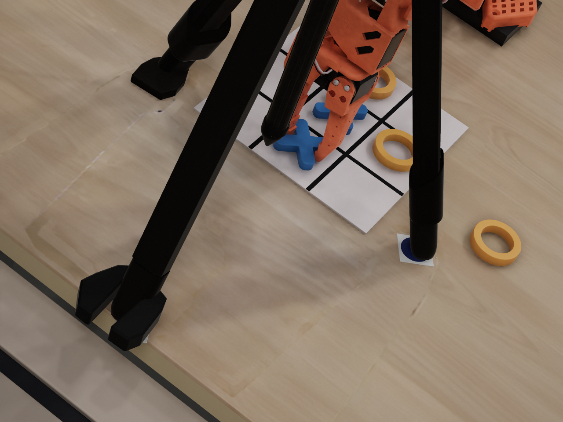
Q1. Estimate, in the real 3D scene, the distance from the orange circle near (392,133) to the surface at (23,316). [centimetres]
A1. Roughly 35.5 cm in a straight line.

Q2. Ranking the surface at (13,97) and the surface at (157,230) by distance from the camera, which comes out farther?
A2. The farther one is the surface at (13,97).

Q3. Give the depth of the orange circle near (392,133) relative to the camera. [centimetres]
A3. The orange circle near (392,133) sits about 106.9 cm away.

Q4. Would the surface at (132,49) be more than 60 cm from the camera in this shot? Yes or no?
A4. yes

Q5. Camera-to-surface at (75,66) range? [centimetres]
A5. About 103.4 cm from the camera.

